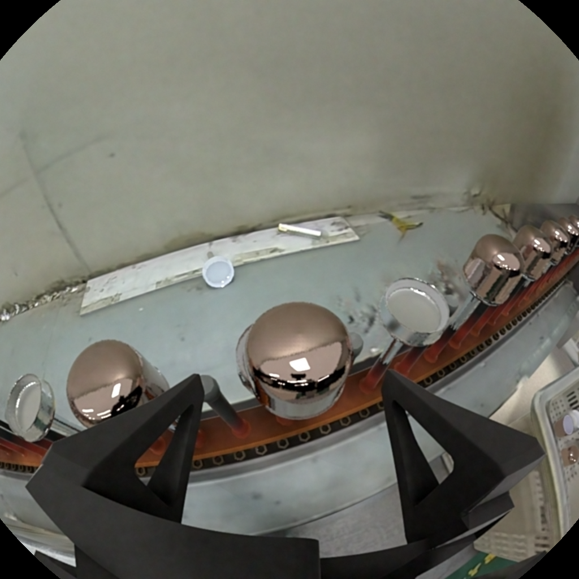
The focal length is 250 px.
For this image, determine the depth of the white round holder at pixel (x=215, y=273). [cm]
42.1 cm, roughly.
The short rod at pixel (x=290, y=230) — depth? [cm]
Estimated at 51.4 cm.
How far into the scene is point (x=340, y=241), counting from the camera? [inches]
The depth is 20.0 in.
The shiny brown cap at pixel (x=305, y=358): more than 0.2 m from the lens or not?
nope
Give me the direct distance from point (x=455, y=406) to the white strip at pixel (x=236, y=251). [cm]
That's roughly 46.6 cm.
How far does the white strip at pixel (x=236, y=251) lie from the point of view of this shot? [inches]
19.2 in, roughly.
